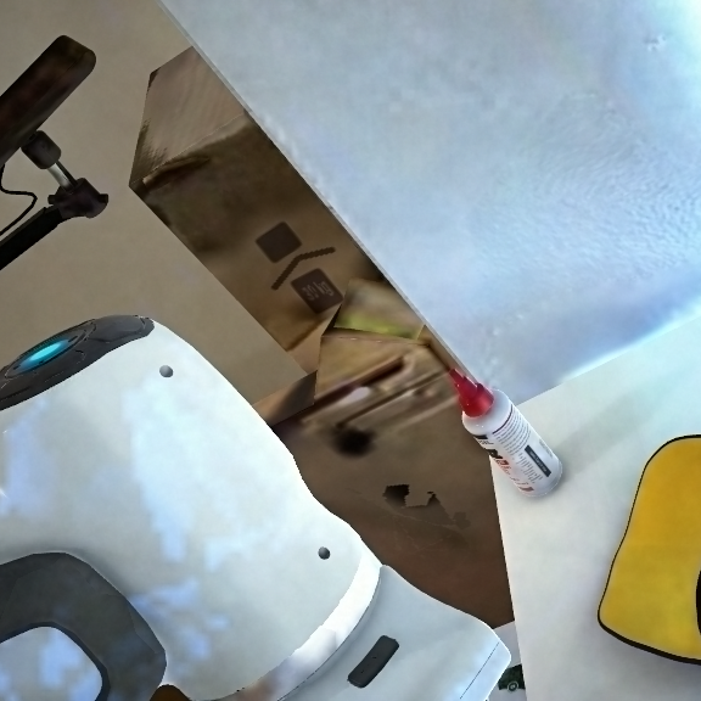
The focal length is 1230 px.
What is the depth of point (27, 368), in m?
0.421
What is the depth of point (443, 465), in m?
1.492
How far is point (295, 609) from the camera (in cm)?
42.7
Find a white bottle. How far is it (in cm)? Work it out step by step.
Position in the image: (512, 435)
Opposite edges: (494, 461), (532, 429)
Span in pixels = √((532 − 494)² + (461 − 429)²) = 50 px
Physical span ≈ 4.0 cm
Depth = focal length × physical span ÷ span in pixels = 1230 × 4.0 ÷ 50 = 98.4 cm
